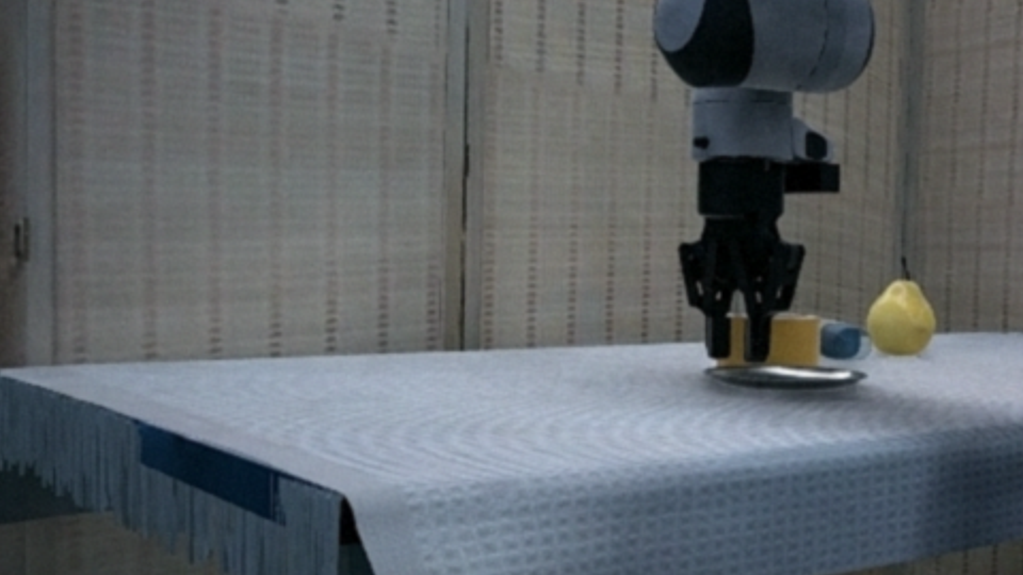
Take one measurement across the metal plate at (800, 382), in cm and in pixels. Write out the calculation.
Physical size: about 12.5 cm
Edges: (712, 378), (865, 378)
Size in the image = 865 - 712 = 153 px
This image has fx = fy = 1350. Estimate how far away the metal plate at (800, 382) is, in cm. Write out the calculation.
Depth = focal length * physical size / size in the image = 1350 * 12.5 / 153 = 110.3 cm
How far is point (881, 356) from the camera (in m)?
1.514
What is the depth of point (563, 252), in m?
1.686
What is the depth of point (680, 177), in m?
1.817
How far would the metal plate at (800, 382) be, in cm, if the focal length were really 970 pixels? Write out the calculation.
Depth = focal length * physical size / size in the image = 970 * 12.5 / 153 = 79.2 cm
